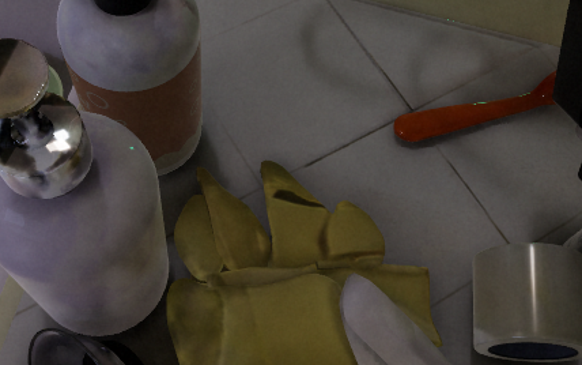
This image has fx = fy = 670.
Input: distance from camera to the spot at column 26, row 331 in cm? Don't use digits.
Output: thirty-five centimetres
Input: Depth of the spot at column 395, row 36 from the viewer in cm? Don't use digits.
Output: forty-six centimetres
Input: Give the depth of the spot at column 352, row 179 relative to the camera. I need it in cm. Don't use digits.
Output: forty-one centimetres
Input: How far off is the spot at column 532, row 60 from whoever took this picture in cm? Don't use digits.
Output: forty-seven centimetres
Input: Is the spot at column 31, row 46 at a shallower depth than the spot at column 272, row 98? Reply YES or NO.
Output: YES
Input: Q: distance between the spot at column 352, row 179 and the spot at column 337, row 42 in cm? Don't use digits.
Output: ten centimetres
